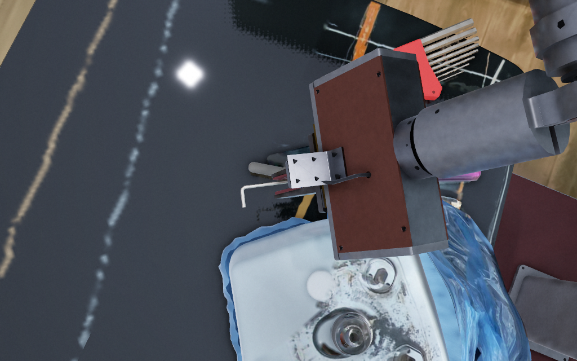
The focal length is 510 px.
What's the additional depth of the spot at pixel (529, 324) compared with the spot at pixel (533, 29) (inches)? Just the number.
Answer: 32.3
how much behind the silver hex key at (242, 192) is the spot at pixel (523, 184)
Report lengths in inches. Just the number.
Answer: 28.6
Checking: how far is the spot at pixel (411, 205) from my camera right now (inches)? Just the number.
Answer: 14.3
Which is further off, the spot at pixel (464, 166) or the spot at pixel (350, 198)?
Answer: spot at pixel (350, 198)
